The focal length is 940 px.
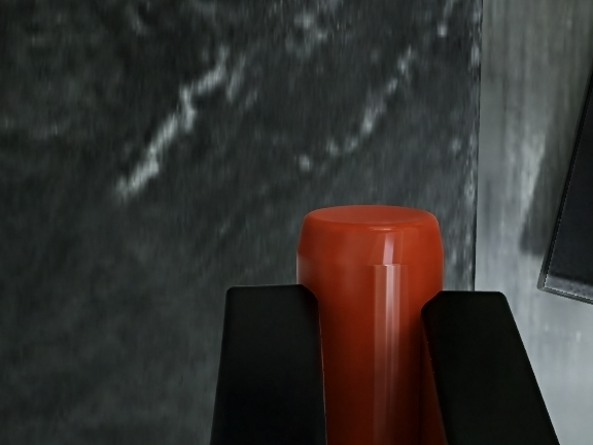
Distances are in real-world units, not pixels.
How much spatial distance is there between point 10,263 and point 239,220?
78mm

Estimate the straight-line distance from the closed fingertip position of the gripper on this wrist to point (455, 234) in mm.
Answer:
235

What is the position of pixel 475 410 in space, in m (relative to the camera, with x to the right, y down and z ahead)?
(0.012, 0.012, 0.061)

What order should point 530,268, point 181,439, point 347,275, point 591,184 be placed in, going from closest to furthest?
point 347,275 → point 181,439 → point 591,184 → point 530,268

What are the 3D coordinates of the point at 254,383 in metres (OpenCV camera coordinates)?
(-0.003, 0.011, 0.063)

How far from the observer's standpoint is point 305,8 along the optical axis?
0.316 m

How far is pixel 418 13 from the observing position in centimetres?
31.4

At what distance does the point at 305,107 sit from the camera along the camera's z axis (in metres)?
0.314

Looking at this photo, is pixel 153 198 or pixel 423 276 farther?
pixel 153 198

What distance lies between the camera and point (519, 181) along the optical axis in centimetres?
117.0

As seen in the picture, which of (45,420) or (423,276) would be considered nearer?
(423,276)

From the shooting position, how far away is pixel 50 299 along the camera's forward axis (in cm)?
31.5

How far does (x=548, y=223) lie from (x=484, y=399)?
114.5cm

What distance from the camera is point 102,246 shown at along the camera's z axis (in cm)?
31.5

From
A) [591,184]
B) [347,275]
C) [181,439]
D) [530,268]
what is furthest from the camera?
[530,268]

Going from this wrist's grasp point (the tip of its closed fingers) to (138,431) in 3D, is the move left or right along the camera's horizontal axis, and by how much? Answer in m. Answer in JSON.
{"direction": "left", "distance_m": 0.058}

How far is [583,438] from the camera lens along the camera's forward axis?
115.5 cm

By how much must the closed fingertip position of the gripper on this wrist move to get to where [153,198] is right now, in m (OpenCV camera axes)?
(-0.054, -0.022, 0.234)

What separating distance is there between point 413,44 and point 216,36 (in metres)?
0.066

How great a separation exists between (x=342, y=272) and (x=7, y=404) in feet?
0.877

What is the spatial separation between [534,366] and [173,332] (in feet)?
3.025

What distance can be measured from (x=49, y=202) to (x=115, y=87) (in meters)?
0.044

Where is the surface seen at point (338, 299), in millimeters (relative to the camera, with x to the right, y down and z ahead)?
(3, 6, 73)

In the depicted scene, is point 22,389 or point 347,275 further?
point 22,389

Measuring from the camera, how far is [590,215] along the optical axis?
1084mm

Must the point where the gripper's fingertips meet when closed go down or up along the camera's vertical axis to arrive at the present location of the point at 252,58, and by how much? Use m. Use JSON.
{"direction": "up", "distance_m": 0.069}

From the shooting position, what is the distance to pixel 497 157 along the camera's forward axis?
1.173 m
